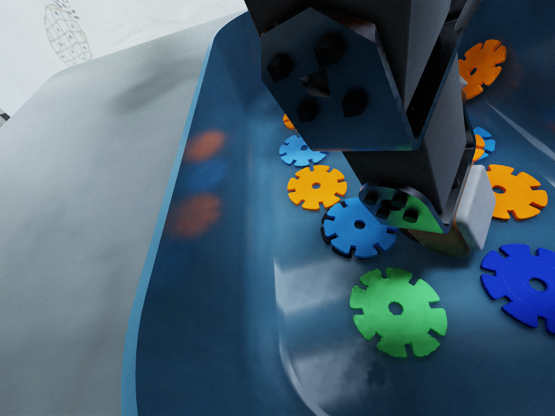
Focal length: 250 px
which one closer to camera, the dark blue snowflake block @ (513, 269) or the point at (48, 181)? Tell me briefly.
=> Going with the dark blue snowflake block @ (513, 269).
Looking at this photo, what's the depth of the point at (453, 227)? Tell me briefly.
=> Estimated at 0.082 meters.
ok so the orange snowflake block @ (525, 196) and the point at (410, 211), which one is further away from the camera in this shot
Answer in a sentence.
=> The orange snowflake block @ (525, 196) is further.
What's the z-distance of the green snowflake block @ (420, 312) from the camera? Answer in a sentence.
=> The green snowflake block @ (420, 312) sits about 0.092 meters away.
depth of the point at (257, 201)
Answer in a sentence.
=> I'd estimate 0.138 meters.
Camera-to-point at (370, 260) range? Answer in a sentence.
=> I'd estimate 0.110 meters.
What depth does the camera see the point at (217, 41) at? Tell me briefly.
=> Approximately 0.145 meters.
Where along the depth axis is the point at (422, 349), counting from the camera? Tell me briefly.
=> Approximately 0.085 meters.
